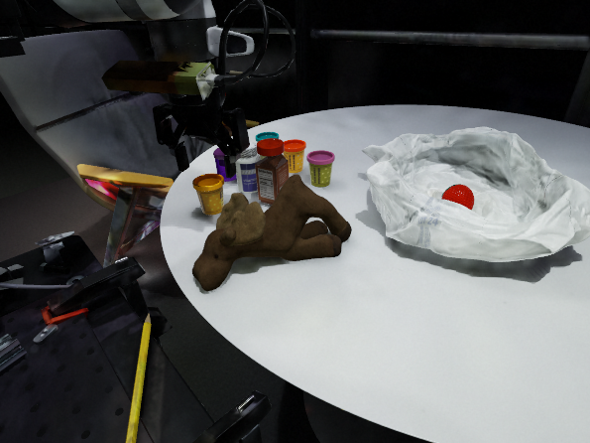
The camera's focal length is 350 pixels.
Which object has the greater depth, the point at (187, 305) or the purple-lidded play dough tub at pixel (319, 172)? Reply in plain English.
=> Of the point at (187, 305) and the purple-lidded play dough tub at pixel (319, 172), the more remote from the camera is the point at (187, 305).
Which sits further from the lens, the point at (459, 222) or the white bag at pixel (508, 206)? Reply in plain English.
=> Of the white bag at pixel (508, 206) and the point at (459, 222), the more distant from the viewpoint is the white bag at pixel (508, 206).
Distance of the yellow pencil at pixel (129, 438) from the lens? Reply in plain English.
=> The distance from the camera to the yellow pencil at pixel (129, 438) is 26.0 cm.
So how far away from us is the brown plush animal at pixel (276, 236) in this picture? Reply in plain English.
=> The estimated depth of the brown plush animal at pixel (276, 236) from the camera is 44.9 cm.
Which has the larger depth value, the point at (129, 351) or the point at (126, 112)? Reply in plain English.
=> As for the point at (129, 351) and the point at (126, 112), the farther away is the point at (126, 112).
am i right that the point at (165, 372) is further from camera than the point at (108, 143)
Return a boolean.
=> false
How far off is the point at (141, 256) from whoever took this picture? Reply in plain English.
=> From the lens, the point at (141, 256) is about 170.2 cm away.
